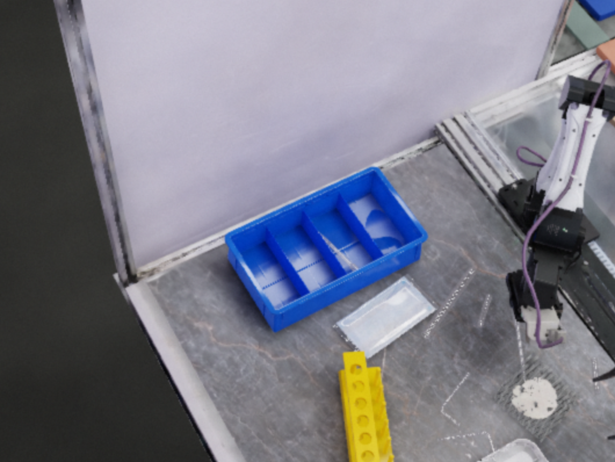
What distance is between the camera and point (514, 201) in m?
2.089

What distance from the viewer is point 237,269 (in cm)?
197.6

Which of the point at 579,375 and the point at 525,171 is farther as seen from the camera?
the point at 525,171

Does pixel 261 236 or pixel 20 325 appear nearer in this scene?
pixel 261 236

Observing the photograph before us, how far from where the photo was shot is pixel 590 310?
1983mm

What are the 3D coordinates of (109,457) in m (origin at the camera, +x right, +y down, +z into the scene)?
(-0.491, 0.564, 2.574)

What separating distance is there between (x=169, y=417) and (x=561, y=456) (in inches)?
45.18

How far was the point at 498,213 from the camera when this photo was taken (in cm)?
211.8

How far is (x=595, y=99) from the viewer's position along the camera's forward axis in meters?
1.674

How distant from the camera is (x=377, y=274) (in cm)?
197.3

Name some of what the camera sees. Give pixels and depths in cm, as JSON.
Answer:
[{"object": "blue plastic tray", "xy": [389, 238], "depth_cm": 204.7}, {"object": "pale rectangular packet", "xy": [404, 311], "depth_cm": 195.8}, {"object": "mesh square", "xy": [540, 397], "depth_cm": 187.9}]

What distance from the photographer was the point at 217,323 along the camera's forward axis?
1937mm

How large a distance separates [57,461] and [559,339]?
55.29 inches

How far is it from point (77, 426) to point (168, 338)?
81.9 cm

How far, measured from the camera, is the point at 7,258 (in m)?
2.859

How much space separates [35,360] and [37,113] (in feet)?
2.683

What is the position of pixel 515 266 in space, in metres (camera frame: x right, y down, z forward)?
(0.419, 0.071, 2.029)

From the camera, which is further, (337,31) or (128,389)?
(128,389)
